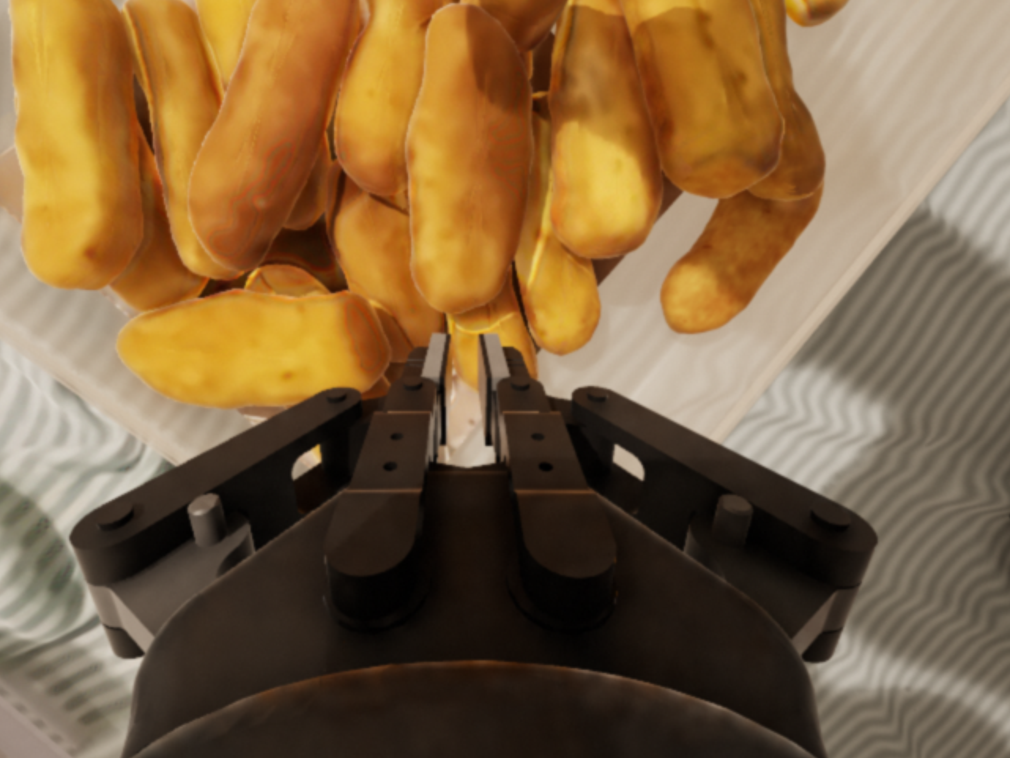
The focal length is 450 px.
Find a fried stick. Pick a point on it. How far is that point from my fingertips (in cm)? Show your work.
Where the fingertips would meet: at (465, 368), depth ≈ 15.5 cm
Fried stick: at (456, 274), depth ≈ 17.4 cm
Ahead = object depth − fingertip depth = 17.4 − 15.5 = 1.9 cm
Right of the fingertips ≈ -0.3 cm
Down from the fingertips ≈ -3.4 cm
Total distance = √(ahead² + right² + down²) = √(1.9² + (-0.3)² + (-3.4)²) = 3.9 cm
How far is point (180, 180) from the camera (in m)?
0.175
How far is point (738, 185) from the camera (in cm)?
17.3
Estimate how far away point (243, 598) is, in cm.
6.1
